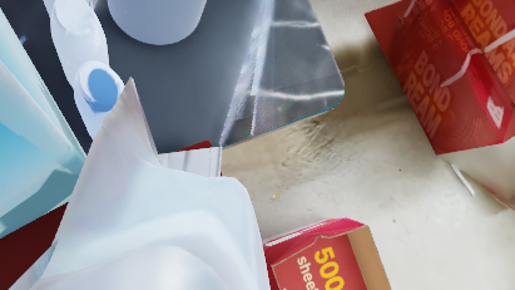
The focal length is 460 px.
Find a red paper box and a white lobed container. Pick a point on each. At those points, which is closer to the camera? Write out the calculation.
Red paper box: at (371, 264), depth ≈ 99.8 cm
White lobed container: at (84, 35), depth ≈ 23.6 cm
Depths: 23.6 < 99.8
Closer to the camera: white lobed container
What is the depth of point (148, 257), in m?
0.125
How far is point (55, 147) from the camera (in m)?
0.149
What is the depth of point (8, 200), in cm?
17.9
